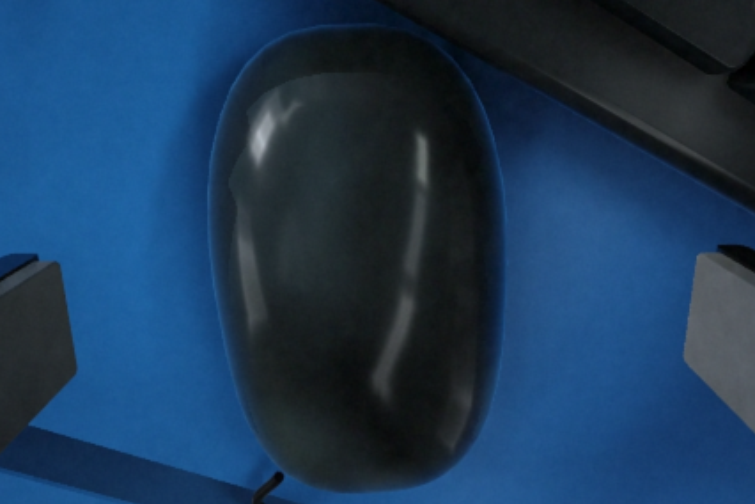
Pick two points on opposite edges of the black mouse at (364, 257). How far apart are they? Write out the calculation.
Physical size ≈ 5.2 cm
Opposite edges: (211, 263), (506, 253)
Size in the image = √((506 - 211)² + (263 - 253)²) = 295 px
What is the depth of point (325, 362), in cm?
10.5
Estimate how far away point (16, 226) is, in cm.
12.8
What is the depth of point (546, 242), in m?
0.14
